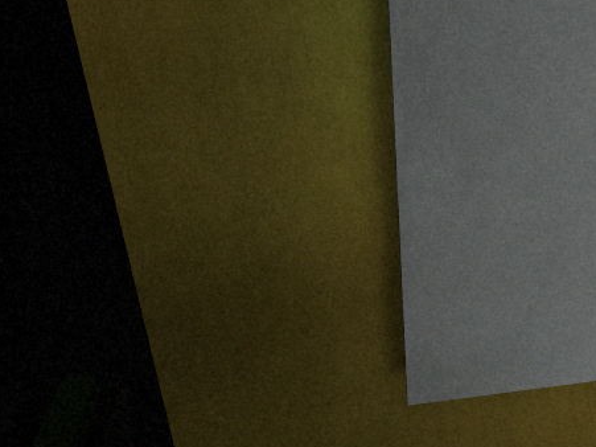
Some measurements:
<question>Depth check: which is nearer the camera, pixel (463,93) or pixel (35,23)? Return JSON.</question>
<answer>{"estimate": "pixel (463,93)"}</answer>
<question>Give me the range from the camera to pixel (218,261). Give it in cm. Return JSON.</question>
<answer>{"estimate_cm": 60.3}</answer>
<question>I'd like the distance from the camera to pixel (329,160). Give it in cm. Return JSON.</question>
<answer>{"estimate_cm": 59.5}</answer>
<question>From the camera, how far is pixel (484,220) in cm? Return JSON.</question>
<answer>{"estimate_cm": 56.2}</answer>
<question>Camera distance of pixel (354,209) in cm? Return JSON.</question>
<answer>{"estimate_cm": 60.3}</answer>
